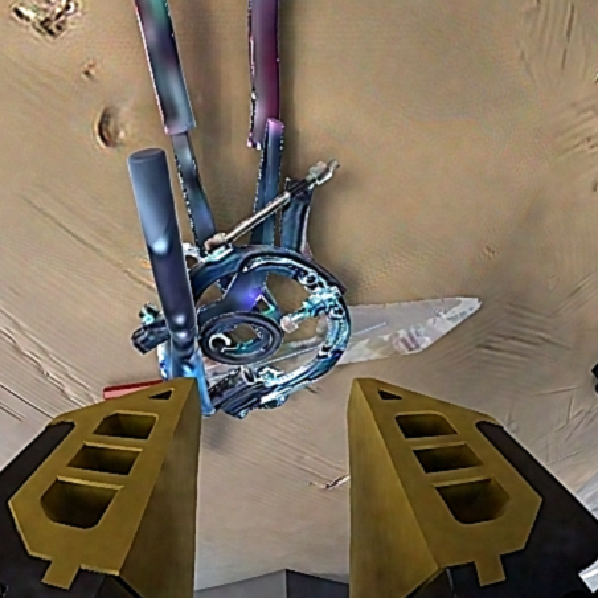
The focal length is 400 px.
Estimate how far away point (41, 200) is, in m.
0.203
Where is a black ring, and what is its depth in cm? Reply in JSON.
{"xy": [205, 345], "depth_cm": 21.6}
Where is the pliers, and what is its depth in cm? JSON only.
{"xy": [184, 154], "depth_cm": 17.3}
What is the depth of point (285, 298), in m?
0.233
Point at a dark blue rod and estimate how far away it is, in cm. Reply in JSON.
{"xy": [154, 193], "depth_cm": 15.0}
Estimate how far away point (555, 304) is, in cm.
23.4
